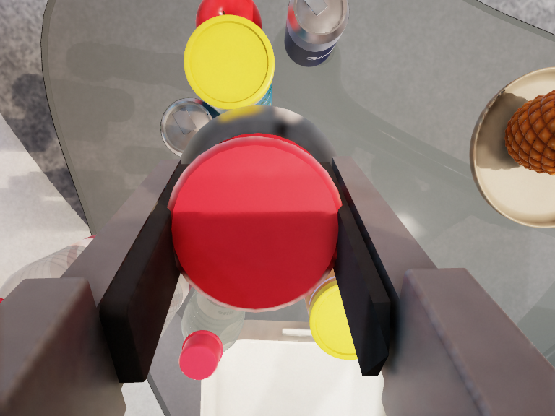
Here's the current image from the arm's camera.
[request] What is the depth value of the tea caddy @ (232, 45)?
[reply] The camera is separated from the tea caddy @ (232, 45) by 11.0 inches.
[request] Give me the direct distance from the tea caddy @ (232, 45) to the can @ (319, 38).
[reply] The distance of the tea caddy @ (232, 45) from the can @ (319, 38) is about 4.8 inches.
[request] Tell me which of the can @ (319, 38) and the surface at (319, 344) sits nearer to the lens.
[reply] Measured from the camera, the closer of the can @ (319, 38) and the surface at (319, 344) is the surface at (319, 344).
